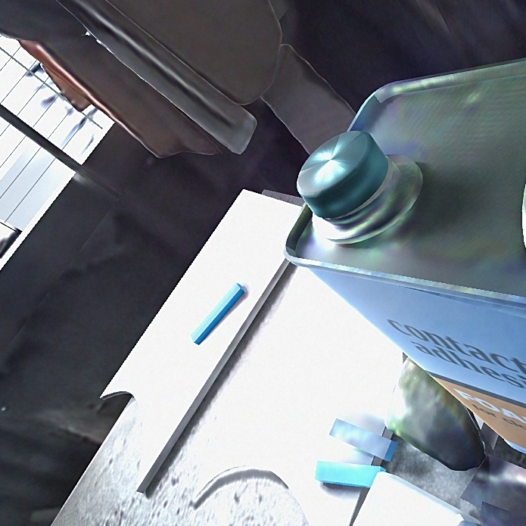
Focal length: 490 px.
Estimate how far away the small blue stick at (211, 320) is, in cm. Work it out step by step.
True size ≈ 10.7 cm
Edge pixels: (193, 342), (241, 286)
Size in pixels = √((241 - 193)² + (342 - 286)²) = 74 px
Depth = focal length · true size / size in pixels = 490 · 10.7 / 74 = 70.9 cm
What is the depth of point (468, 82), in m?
0.22
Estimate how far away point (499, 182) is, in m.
0.18
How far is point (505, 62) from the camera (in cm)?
20.7
